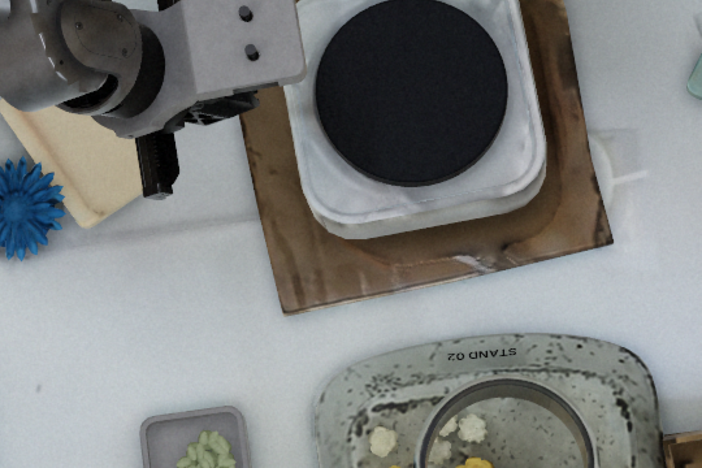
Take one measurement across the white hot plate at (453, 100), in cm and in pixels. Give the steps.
Physical size ~ 13.5 cm
Opposite edges: (287, 107), (530, 62)
Apparent size = sqrt((530 - 287)**2 + (107 - 62)**2) = 247 px
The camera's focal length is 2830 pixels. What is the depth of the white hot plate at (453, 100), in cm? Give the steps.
Distance = focal length * physical size / apparent size = 2830 * 13.5 / 247 = 154.7 cm
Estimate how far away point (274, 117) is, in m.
1.598
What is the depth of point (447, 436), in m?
1.536
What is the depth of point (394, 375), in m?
1.551
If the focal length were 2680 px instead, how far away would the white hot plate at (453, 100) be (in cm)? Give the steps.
Distance = focal length * physical size / apparent size = 2680 * 13.5 / 247 = 146.5 cm
